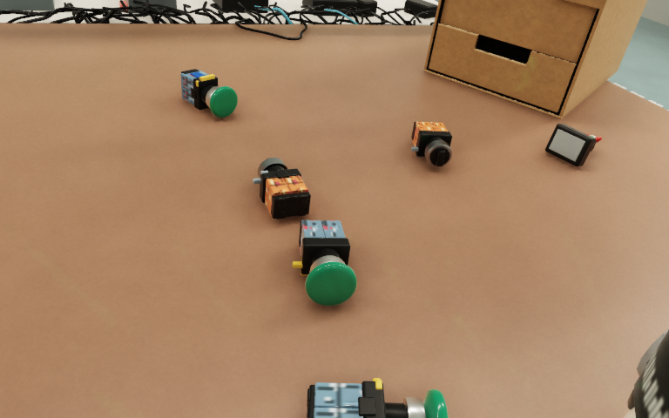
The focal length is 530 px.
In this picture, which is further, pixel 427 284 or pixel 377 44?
pixel 377 44

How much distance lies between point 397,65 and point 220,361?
69.0cm

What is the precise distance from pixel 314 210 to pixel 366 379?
0.204 m

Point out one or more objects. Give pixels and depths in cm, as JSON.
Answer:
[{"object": "small black grey block", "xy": [573, 151], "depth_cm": 67.0}]

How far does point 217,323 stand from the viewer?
39.3 cm

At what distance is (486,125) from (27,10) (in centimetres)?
84.1

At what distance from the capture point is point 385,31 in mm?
1098

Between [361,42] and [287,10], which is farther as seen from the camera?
[287,10]

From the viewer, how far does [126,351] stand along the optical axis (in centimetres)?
36.3

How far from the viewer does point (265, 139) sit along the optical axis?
0.641 meters

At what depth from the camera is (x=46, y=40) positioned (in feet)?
2.727

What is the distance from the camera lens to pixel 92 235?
458 mm

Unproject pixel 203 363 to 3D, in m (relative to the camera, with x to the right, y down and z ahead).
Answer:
(-0.089, 0.105, 0.362)

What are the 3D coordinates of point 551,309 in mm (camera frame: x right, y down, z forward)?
(182, 84, 448)

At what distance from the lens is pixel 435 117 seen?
757 mm

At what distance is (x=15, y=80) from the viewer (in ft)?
2.288

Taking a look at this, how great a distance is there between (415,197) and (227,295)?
9.60 inches

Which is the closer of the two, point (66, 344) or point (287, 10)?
point (66, 344)
